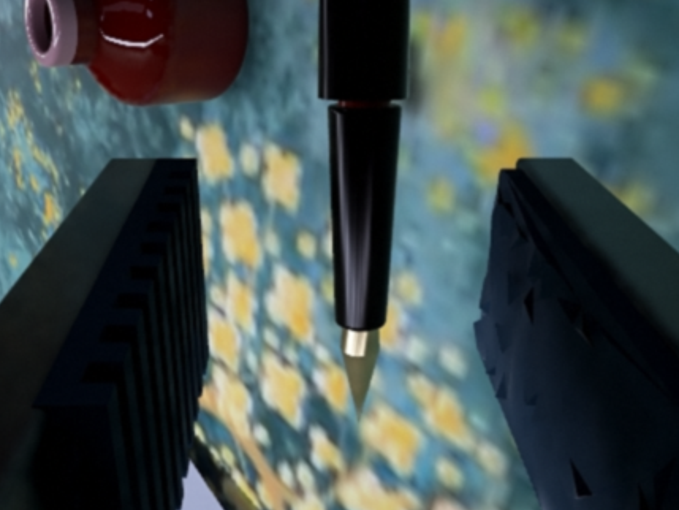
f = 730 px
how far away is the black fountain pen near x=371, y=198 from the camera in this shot Maybe 93 mm.
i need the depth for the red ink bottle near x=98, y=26 I'd say 180 mm.
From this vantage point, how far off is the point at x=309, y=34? Estimated at 183 mm.
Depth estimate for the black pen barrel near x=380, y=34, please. It's 86 mm away.
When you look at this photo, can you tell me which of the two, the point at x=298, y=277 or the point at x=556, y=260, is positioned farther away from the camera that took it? the point at x=298, y=277
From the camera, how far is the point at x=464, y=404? About 171 mm.
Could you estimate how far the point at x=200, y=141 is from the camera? The depth is 230 mm.
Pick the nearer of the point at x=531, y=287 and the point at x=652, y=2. The closer one is the point at x=531, y=287.
